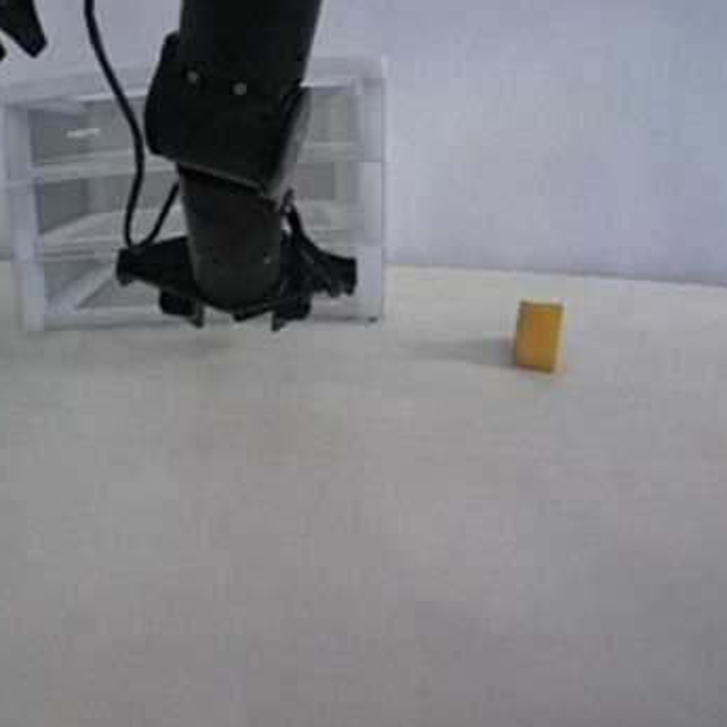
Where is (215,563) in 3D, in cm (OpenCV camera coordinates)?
(-5.9, 8.3, 21.5)

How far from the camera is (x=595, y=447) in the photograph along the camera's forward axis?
304 mm

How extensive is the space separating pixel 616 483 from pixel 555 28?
0.58 m

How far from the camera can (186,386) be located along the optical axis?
37.2 centimetres

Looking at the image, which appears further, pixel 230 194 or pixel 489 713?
pixel 230 194

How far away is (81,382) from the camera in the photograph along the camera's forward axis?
371 mm

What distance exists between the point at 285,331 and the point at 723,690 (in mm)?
413

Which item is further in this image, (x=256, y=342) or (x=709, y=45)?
(x=709, y=45)

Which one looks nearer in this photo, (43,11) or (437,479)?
(437,479)

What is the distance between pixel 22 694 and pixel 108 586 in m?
0.06

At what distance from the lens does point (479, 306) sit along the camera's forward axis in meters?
0.56

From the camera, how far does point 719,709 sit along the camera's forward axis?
139mm

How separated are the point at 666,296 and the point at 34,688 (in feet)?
2.31

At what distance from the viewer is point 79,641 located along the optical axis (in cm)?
16.6

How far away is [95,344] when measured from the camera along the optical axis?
1.453 feet

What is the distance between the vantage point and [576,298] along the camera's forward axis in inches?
23.58

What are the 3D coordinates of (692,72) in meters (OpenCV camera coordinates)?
(0.441, -0.368, 0.578)
